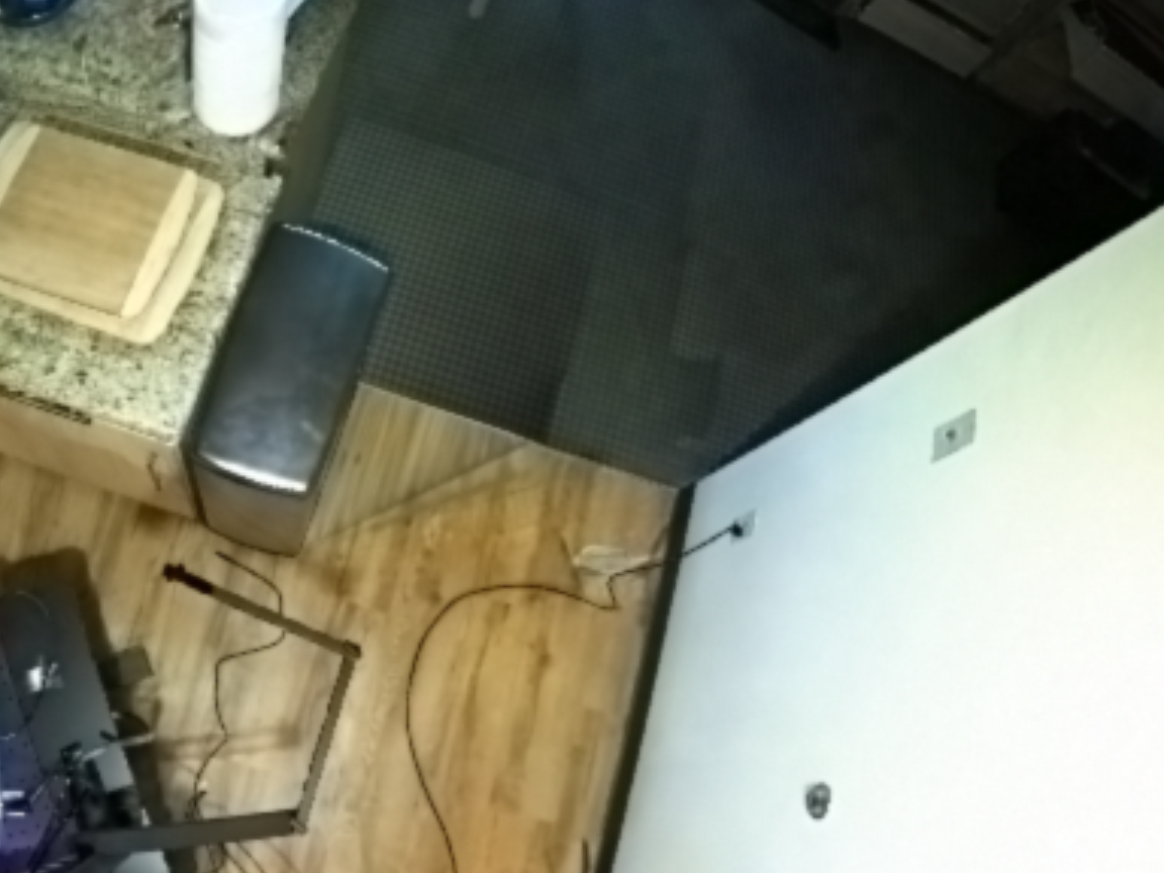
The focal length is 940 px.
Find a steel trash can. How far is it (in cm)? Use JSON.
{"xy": [289, 310], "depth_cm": 166.1}
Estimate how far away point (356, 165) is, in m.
2.509
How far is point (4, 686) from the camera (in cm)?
124.5
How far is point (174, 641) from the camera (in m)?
2.030
